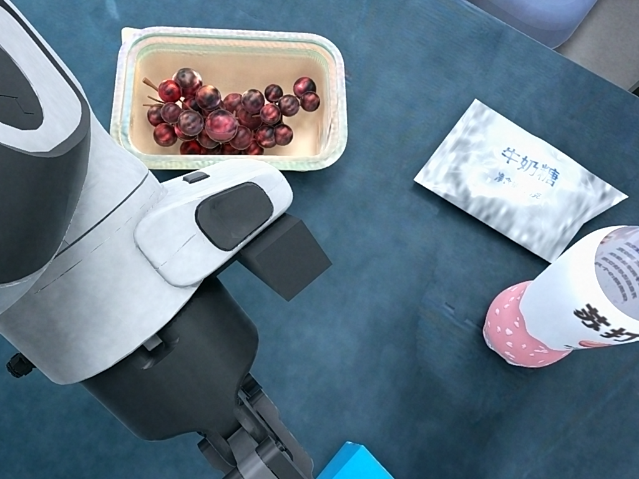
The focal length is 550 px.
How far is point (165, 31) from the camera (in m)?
0.460
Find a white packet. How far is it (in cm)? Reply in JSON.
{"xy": [468, 159], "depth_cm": 48.6}
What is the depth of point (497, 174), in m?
0.475
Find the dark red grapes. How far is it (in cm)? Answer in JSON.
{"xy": [208, 120], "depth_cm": 44.3}
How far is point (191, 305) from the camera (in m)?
0.229
